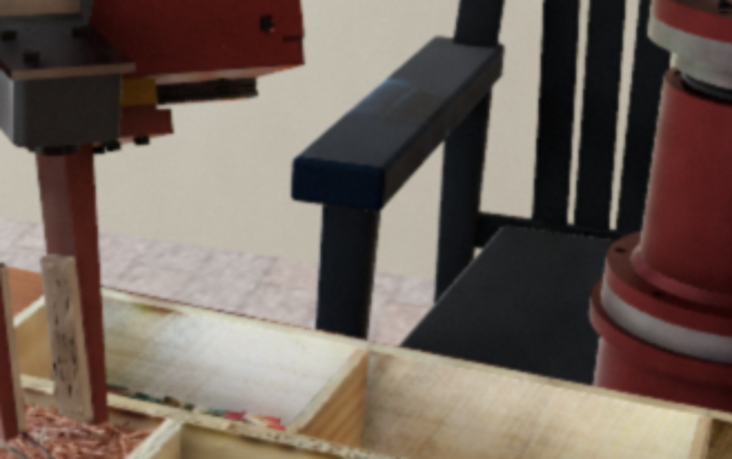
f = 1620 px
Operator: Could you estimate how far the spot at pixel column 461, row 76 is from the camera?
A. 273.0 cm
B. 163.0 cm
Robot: B
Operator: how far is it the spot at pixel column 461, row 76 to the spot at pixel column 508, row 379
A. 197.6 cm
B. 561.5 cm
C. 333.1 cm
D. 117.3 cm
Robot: D
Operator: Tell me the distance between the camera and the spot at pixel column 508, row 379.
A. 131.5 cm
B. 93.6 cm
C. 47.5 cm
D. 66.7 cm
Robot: C
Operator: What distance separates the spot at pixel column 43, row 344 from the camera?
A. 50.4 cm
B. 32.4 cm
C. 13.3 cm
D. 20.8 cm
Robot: A
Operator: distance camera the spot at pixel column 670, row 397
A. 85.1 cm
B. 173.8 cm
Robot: A
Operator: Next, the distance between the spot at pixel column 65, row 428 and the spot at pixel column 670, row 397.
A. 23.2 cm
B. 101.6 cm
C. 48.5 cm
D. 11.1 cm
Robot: C
